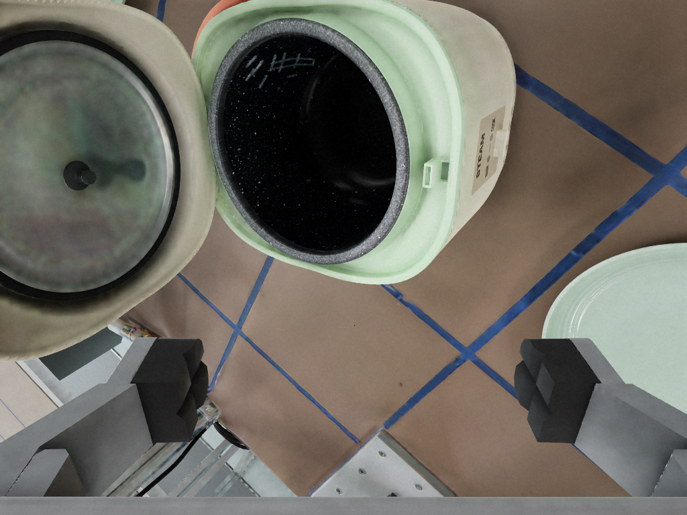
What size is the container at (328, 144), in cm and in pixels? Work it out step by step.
Real size ~ 14.3 cm
Edges: (269, 20), (349, 261)
Apparent size = sqrt((349 - 269)**2 + (261 - 20)**2) = 254 px
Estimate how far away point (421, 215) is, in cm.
25.8
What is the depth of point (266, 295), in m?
0.60
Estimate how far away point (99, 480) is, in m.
0.09
